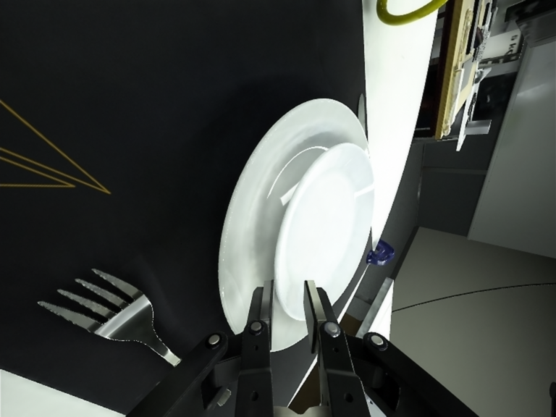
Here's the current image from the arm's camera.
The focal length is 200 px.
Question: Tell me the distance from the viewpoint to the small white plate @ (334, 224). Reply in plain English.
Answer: The small white plate @ (334, 224) sits 23.4cm from the camera.

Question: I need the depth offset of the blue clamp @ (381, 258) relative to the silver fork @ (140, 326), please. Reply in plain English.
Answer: The range offset of the blue clamp @ (381, 258) beyond the silver fork @ (140, 326) is 29.3cm.

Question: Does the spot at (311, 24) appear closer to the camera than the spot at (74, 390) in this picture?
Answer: Nope.

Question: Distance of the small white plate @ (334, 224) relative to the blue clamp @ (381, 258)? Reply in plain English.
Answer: Taking depth into account, the blue clamp @ (381, 258) and the small white plate @ (334, 224) are 24.1cm apart.

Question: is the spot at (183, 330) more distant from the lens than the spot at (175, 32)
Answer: Yep.

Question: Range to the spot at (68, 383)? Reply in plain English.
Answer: From the viewpoint of this photo, the spot at (68, 383) is 9.9cm away.

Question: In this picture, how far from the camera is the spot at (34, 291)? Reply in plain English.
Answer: The picture puts the spot at (34, 291) at a depth of 8.5cm.

